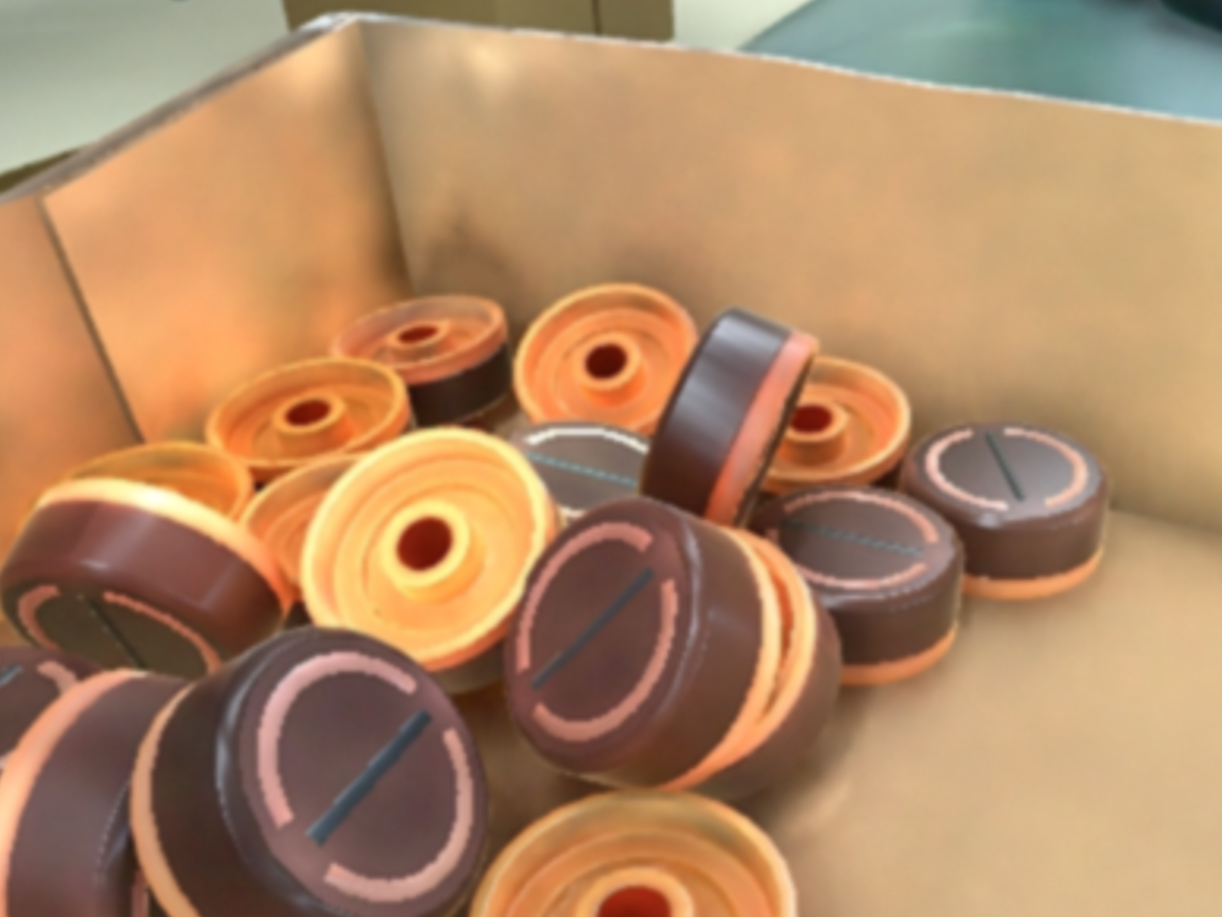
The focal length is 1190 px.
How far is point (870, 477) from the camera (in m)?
0.152
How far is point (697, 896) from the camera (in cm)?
10.4
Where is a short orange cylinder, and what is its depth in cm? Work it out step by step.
Position in the image: (379, 382)
Edges: (205, 439), (509, 334)
Size in the image = √((509 - 205)² + (439 - 334)²) = 322 px
Physical size ≈ 4.6 cm
Distance from the camera = focal length × physical size / size in the image = 1190 × 4.6 / 322 = 17.0 cm
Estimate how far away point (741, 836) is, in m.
0.104
